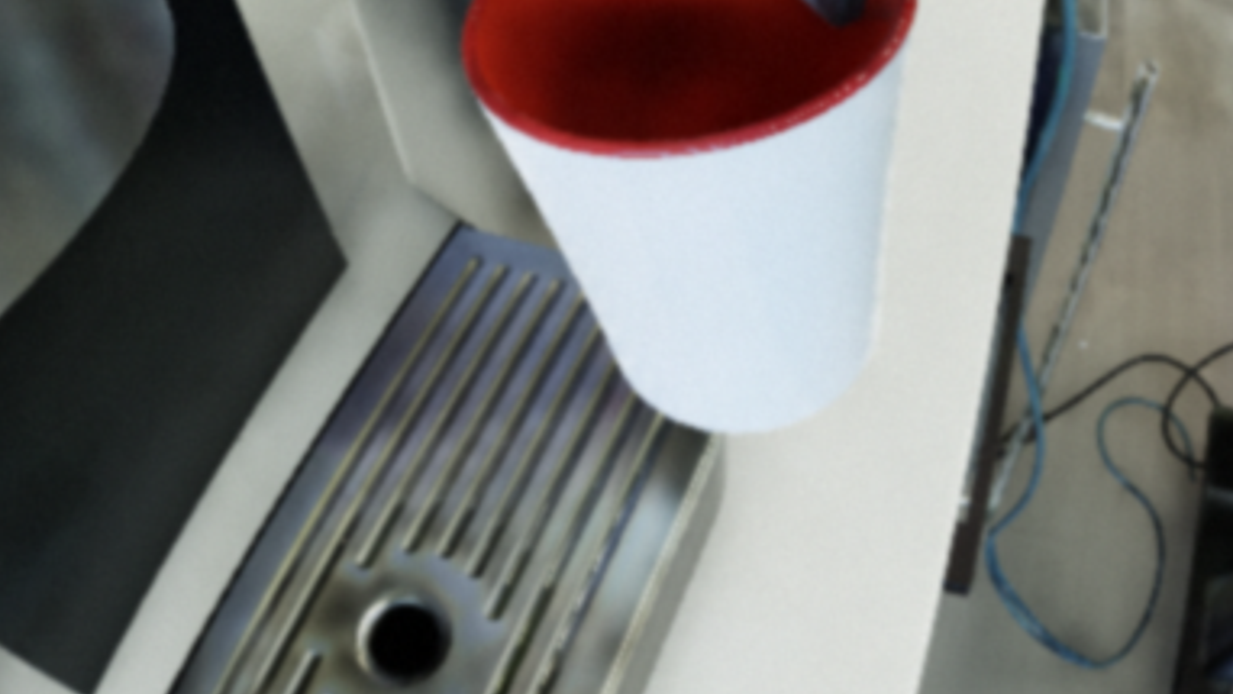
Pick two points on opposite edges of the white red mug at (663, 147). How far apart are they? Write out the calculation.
Real size ≈ 8.0 cm
Edges: (493, 128), (894, 174)
Size in pixels = √((894 − 493)² + (174 − 128)²) = 404 px
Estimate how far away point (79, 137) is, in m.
0.119
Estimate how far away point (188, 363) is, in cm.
30.5
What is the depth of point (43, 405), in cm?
24.2
